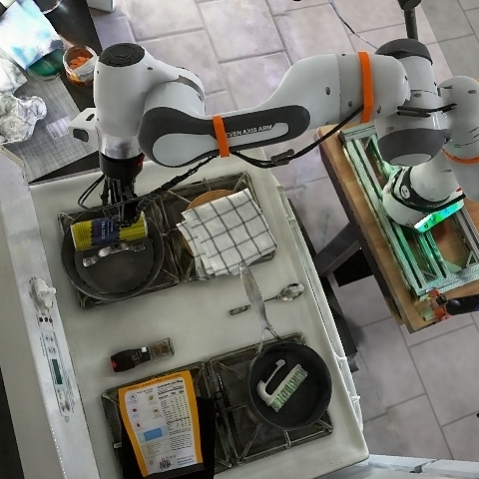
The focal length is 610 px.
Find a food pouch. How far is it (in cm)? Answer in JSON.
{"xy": [148, 417], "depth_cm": 116.5}
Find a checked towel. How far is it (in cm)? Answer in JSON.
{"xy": [212, 239], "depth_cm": 130.3}
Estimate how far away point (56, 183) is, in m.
1.330
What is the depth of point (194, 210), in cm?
131.9
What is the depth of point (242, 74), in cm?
256.8
